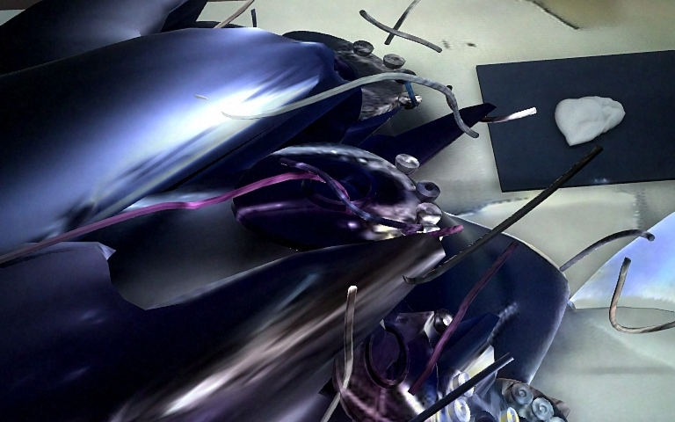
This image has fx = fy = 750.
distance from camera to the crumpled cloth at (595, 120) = 45.6 cm
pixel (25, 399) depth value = 26.6 cm
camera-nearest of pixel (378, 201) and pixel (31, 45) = pixel (378, 201)
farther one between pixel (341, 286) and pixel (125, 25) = pixel (125, 25)
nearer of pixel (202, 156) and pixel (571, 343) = pixel (202, 156)
